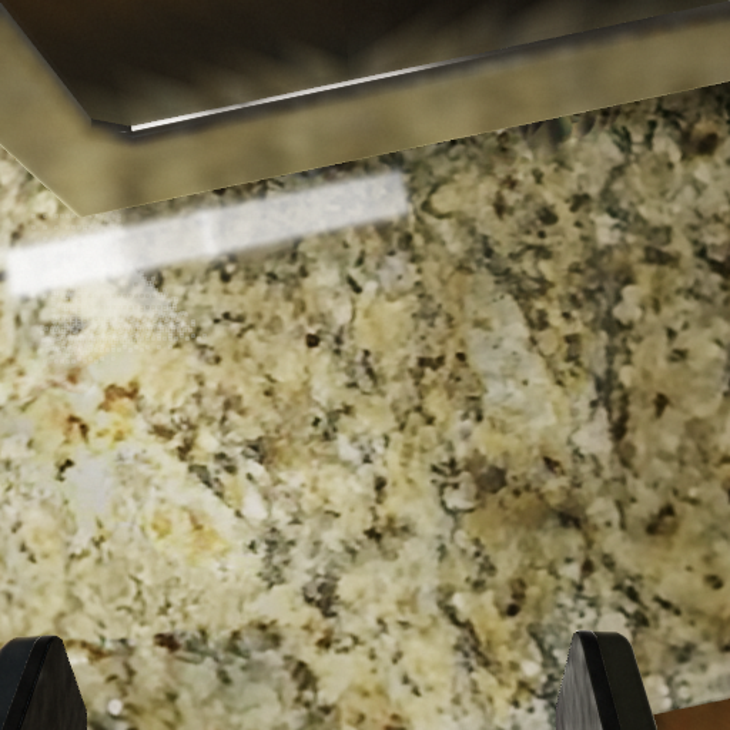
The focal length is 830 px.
Question: Estimate depth: the spot at (438,90). In centimetres, please.
Answer: 22.7

Question: From where the camera sits, does the spot at (194,375) lie nearer than the spot at (116,177)?
Answer: no

Question: distance camera the spot at (184,317)
In centimetres, please.
Answer: 27.8

Question: Could you work out the distance between the spot at (116,177) and the spot at (438,90), in centimetres?
Answer: 9.4

Question: Does the gap between the lens and the spot at (16,532) exceed 36cm?
Answer: no

Question: What's the camera depth reading for the spot at (482,665), in centimetres?
Answer: 25.6

Question: Distance of the spot at (2,713) from the lens, in centimetres?
Answer: 9.2

Question: For the log: distance between the spot at (16,532) and the spot at (2,713), in centimetres?
Answer: 19.0

